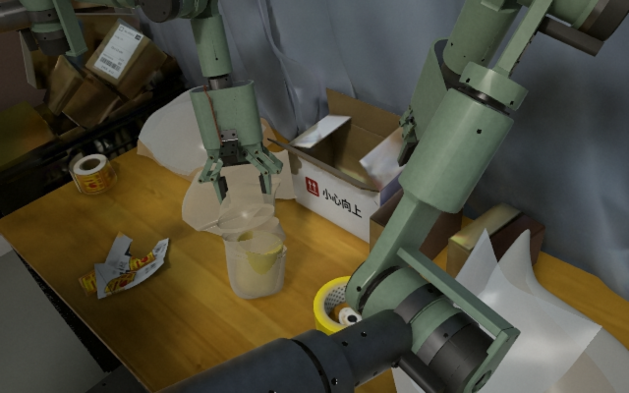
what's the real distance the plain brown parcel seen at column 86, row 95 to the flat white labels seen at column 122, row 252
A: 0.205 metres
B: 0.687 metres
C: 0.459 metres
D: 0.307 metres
C: 0.459 metres
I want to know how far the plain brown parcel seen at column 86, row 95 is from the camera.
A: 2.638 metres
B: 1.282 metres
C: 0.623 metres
B: 1.282 metres
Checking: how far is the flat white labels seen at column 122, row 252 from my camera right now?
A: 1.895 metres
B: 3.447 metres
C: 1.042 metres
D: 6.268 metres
C: 1.042 metres
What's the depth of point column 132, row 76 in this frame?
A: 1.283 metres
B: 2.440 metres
A: 1.283 metres
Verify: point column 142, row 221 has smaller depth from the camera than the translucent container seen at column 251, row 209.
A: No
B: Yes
A: No
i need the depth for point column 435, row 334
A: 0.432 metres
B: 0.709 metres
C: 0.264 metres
A: 0.432 metres
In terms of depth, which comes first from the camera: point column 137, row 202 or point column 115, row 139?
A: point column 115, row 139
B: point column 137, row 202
B: point column 137, row 202
